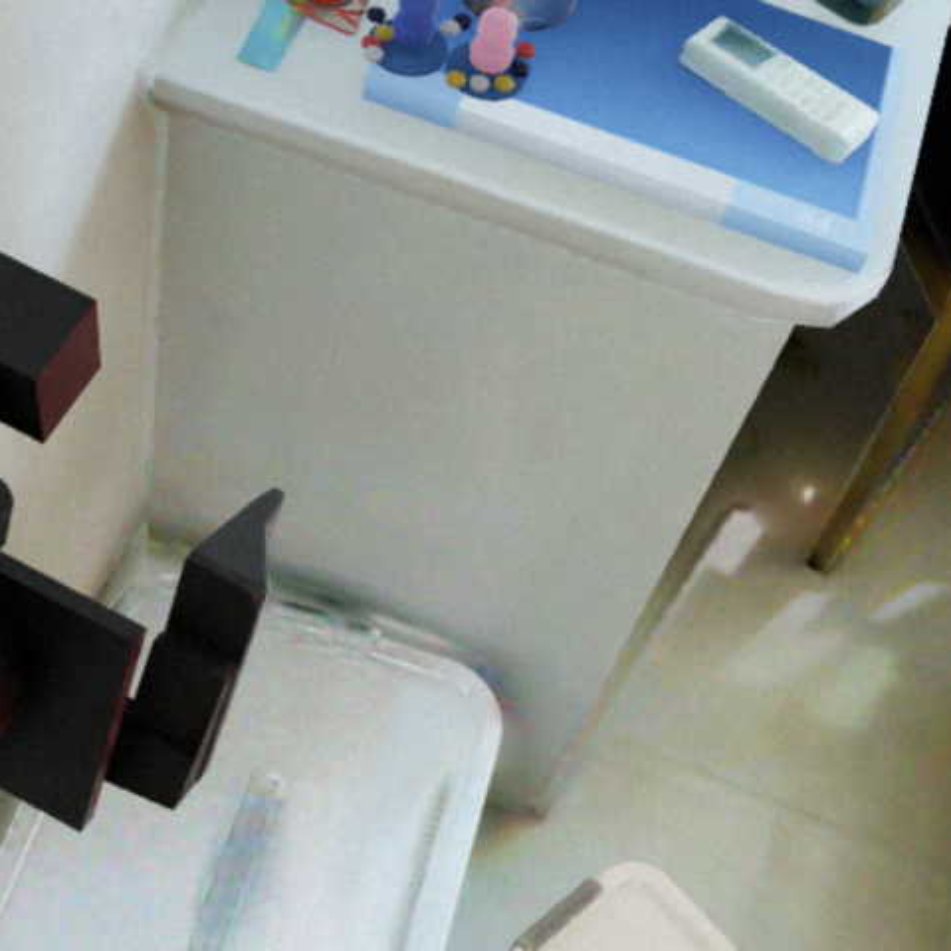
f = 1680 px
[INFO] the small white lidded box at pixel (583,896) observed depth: 1.39 meters.
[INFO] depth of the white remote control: 1.03 meters.
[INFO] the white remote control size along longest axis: 0.12 meters.
